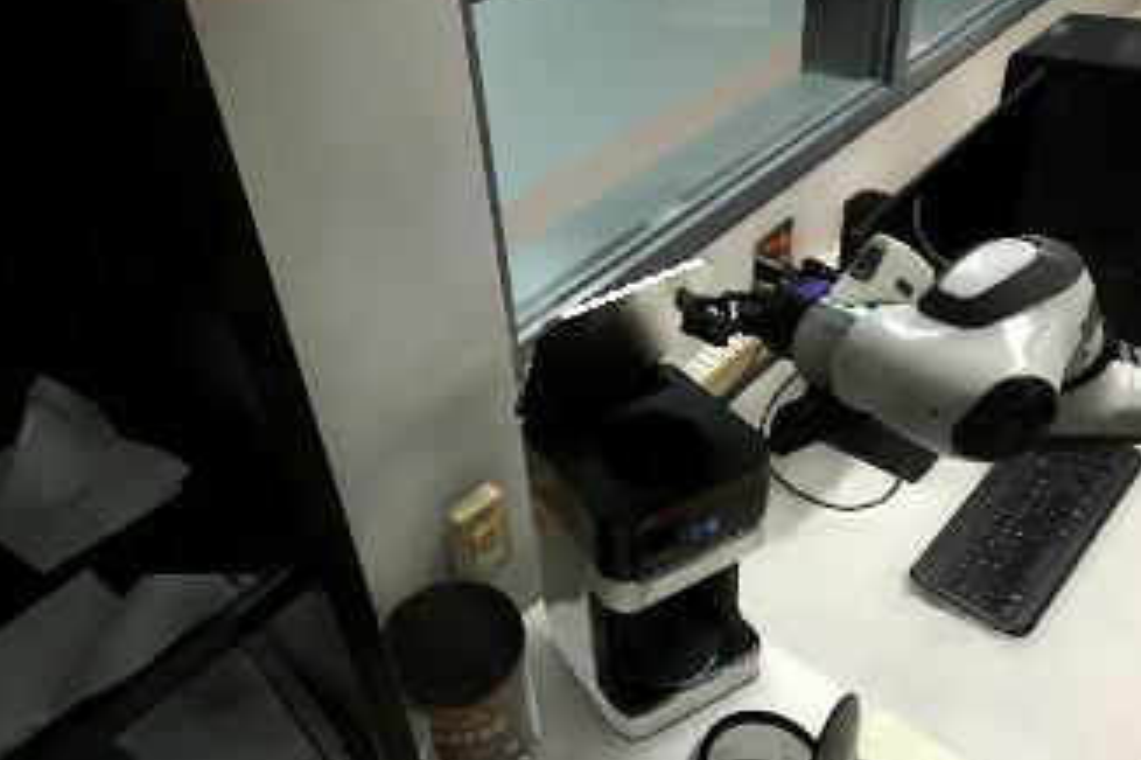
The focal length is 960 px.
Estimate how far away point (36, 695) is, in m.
0.538
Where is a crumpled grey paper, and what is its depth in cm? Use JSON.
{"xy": [54, 464], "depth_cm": 66.8}
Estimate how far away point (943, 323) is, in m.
0.691
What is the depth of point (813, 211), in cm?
175.4
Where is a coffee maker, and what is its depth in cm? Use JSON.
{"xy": [631, 439], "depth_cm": 103.6}
